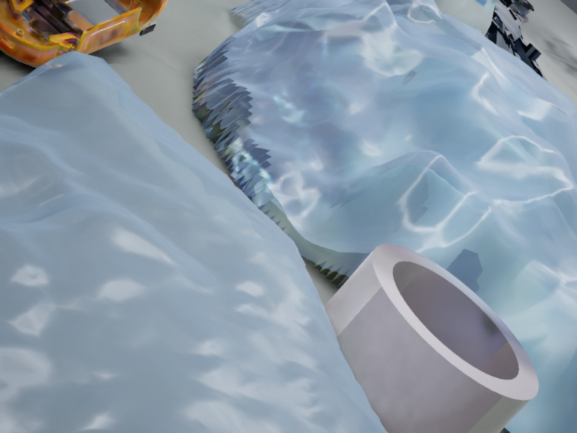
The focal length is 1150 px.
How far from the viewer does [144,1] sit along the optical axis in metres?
0.66

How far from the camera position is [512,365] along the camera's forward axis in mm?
548

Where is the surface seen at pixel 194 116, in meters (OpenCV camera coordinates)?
(-0.054, -0.058, 0.662)

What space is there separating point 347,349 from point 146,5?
25.5 cm

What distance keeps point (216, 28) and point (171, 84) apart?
0.533ft

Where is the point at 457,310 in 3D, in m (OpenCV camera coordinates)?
(0.084, 0.047, 0.576)

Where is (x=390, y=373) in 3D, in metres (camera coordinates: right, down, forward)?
(0.044, 0.068, 0.500)

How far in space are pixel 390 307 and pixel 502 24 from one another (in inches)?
24.50

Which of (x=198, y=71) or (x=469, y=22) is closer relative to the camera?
(x=198, y=71)

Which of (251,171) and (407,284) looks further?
(251,171)

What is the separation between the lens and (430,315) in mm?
580

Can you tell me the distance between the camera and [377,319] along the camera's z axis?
0.51m

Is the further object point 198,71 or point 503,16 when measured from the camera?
point 503,16

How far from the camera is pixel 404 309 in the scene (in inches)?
19.86

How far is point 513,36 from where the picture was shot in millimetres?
1119

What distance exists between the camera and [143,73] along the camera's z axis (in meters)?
0.66

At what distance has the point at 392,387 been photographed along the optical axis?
1.641 ft

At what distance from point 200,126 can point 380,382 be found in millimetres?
216

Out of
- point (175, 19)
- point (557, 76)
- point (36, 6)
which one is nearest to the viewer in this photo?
point (36, 6)

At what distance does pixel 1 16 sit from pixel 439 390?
0.941 ft

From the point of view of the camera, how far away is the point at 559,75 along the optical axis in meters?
1.88

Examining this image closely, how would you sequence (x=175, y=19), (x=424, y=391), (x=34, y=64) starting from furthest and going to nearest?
(x=175, y=19) → (x=34, y=64) → (x=424, y=391)

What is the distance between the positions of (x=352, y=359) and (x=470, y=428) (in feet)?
0.20
